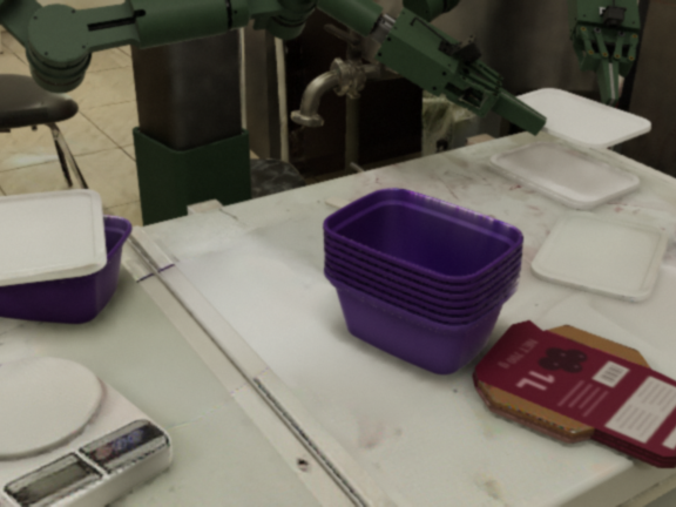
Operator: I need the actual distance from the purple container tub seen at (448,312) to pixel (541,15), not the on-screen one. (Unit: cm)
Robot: 138.5 centimeters
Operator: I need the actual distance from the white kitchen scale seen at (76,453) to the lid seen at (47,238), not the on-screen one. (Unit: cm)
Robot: 26.9 centimeters
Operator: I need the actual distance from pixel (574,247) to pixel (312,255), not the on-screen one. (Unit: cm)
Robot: 30.5 centimeters
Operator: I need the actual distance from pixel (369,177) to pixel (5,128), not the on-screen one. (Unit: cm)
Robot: 176.3 centimeters
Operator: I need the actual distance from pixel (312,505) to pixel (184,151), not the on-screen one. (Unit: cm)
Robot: 80.1 centimeters
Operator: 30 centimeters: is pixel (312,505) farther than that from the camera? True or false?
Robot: true
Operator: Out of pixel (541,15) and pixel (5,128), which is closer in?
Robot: pixel (541,15)
